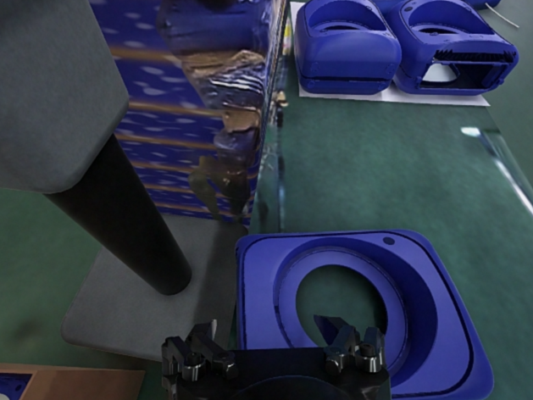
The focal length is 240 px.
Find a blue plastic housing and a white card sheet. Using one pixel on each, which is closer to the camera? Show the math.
Blue plastic housing: at (369, 68), depth ≈ 41.2 cm
White card sheet: at (382, 96), depth ≈ 46.1 cm
Comparison: 41.2 < 46.1
Closer to the camera: blue plastic housing
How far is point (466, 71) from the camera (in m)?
0.497
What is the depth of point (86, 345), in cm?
68.7
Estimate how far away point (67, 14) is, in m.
0.229
